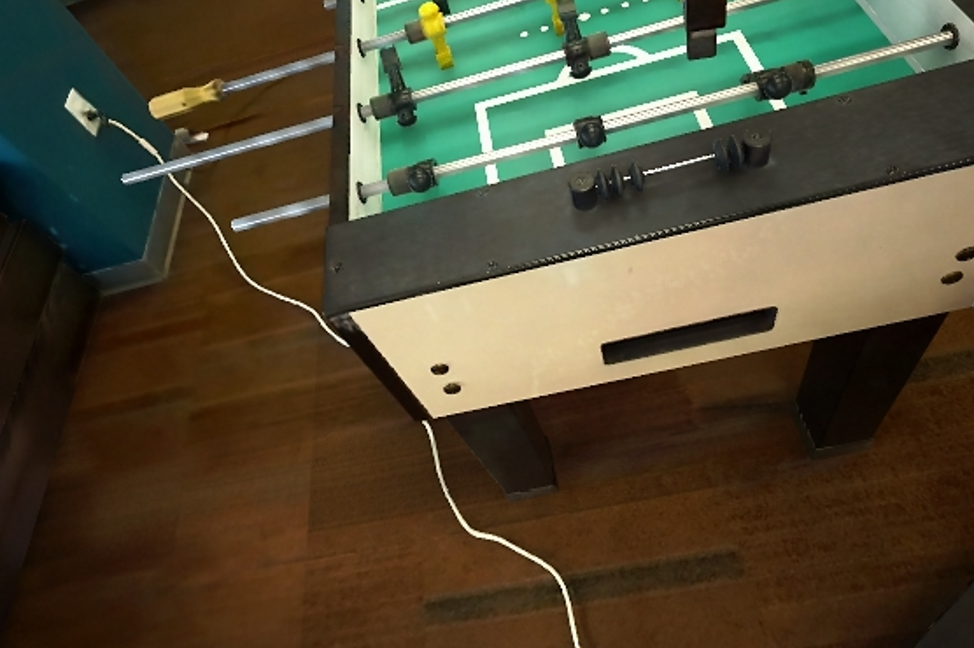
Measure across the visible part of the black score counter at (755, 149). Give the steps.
Physical size ≈ 4.0 cm
Edges: (752, 169), (759, 128)
Apparent size = √((759 - 752)² + (169 - 128)²) = 42 px
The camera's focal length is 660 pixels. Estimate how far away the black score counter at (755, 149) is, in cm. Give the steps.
Depth = focal length · physical size / apparent size = 660 · 4.0 / 42 = 62.9 cm
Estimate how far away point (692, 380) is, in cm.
139.8
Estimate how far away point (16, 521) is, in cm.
156.4
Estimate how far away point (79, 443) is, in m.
1.75
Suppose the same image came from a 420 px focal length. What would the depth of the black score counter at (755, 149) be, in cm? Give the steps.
Depth = focal length · physical size / apparent size = 420 · 4.0 / 42 = 40.0 cm
